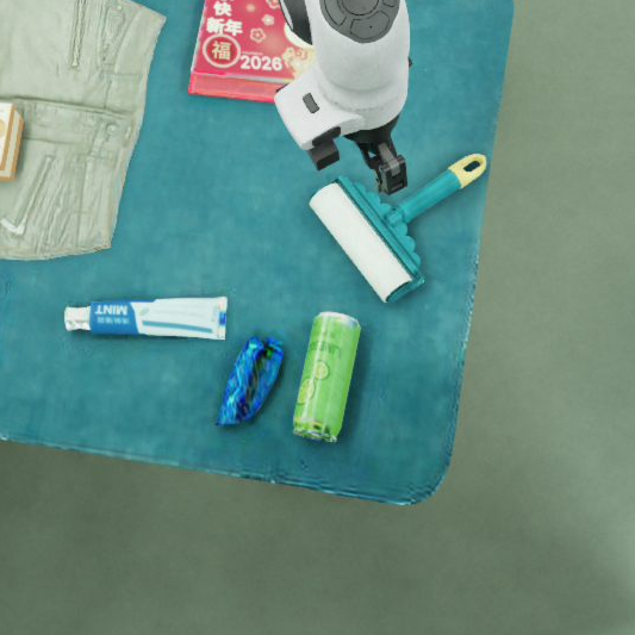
**Let me know the depth of the green drink can at pixel column 316, row 383. I need it in centimeters.**
Close to 126 centimetres.

**Estimate the true distance between pixel column 2, row 27 and the green drink can at pixel column 316, row 383. I need it in centimeters.**
About 68 centimetres apart.

**Tell me whether the blue snack packet at pixel column 243, row 393 is closer to the camera than pixel column 298, row 27. Yes or no?**
no

**How far from the blue snack packet at pixel column 243, row 393 is the lint roller at pixel column 359, row 217 in centimeters?**
It's about 26 centimetres.

**Quick one: depth of pixel column 195, row 317 in centimeters?**
Maybe 134 centimetres.

